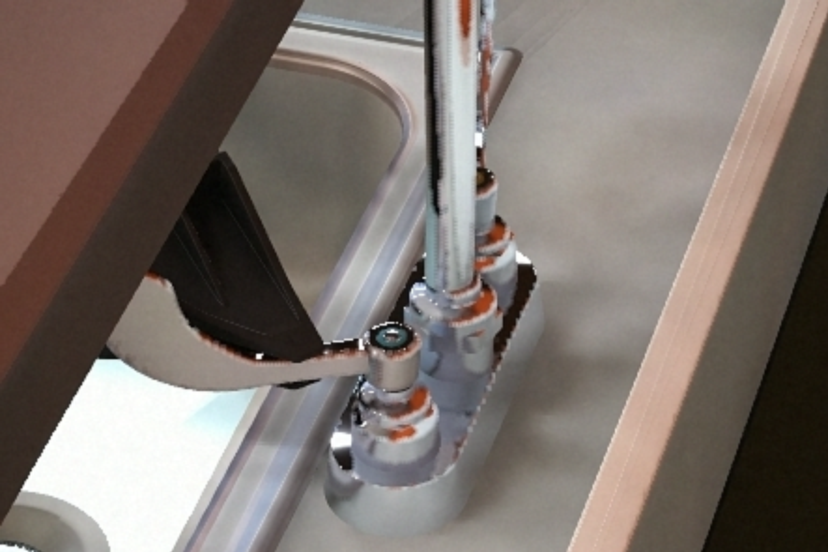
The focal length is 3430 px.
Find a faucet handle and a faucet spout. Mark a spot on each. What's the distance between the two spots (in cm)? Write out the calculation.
Faucet handle: at (185, 352), depth ≈ 115.7 cm
Faucet spout: at (442, 94), depth ≈ 116.2 cm
Offset in the image plane ≈ 12.3 cm
Depth offset = 116.2 − 115.7 = 0.5 cm
Distance = √(offset in the image plane² + depth offset²) = √(12.3² + 0.5²) = 12.3 cm
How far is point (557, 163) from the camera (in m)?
1.382
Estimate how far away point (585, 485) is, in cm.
122.5
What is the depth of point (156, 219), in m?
0.523
